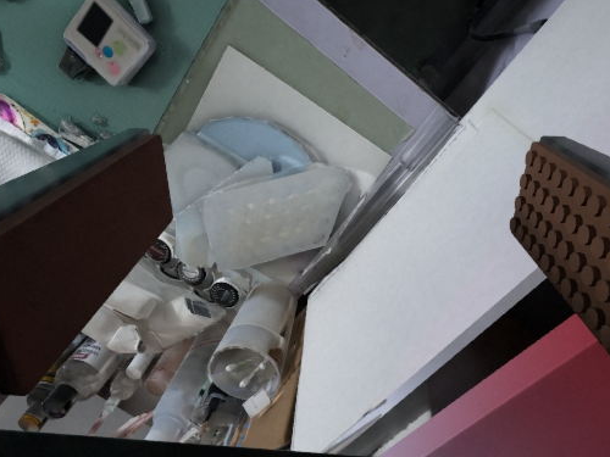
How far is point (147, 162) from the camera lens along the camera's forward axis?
84mm

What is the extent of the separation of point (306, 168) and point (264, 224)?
58 mm

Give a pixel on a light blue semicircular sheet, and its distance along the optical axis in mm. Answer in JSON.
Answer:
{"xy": [278, 144], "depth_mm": 337}

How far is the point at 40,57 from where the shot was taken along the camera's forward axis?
0.341 meters

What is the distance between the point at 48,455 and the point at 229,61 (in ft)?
1.091

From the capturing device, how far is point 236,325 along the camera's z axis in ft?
1.143

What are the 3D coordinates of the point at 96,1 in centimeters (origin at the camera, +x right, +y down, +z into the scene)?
(-14.7, -16.0, 30.2)

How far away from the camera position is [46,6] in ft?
1.061

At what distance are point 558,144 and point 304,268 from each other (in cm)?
32.0

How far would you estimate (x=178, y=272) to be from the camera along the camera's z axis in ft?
1.288

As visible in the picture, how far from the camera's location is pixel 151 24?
1.044 feet

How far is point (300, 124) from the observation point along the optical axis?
0.335 meters

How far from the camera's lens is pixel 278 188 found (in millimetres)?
339

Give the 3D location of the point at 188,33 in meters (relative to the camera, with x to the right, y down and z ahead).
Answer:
(-0.086, -0.144, 0.317)

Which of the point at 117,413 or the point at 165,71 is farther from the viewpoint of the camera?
the point at 117,413

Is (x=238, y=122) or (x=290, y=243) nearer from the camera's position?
(x=238, y=122)

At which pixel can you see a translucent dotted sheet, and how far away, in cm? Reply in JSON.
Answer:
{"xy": [278, 219], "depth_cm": 34.9}

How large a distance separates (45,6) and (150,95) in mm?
97

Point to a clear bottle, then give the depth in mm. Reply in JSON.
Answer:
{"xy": [73, 386], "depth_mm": 360}

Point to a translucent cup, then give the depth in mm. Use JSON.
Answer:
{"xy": [253, 329], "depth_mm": 338}

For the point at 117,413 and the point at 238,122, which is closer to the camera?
the point at 238,122
